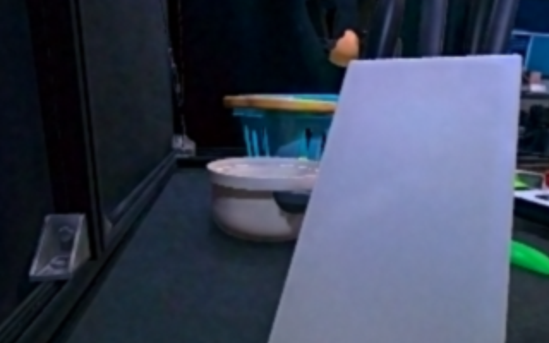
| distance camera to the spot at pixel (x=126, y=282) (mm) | 216 |
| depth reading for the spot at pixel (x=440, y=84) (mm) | 130 |
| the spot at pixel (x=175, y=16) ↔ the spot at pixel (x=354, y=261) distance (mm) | 765 |
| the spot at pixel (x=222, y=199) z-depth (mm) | 280 |
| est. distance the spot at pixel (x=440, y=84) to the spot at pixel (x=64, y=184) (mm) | 203 |
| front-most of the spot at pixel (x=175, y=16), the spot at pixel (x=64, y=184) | spot at pixel (x=64, y=184) |
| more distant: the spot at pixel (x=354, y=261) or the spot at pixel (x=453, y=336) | spot at pixel (x=354, y=261) |
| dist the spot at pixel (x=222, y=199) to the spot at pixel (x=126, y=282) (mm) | 95 |
